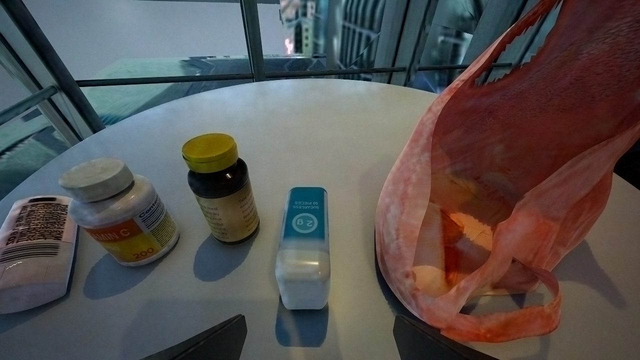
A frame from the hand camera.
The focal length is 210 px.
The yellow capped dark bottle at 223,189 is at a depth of 17 cm.
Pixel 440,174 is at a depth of 32 cm.
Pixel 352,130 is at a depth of 44 cm.
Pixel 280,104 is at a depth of 54 cm.
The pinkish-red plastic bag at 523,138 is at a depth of 27 cm.
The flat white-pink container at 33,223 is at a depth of 20 cm.
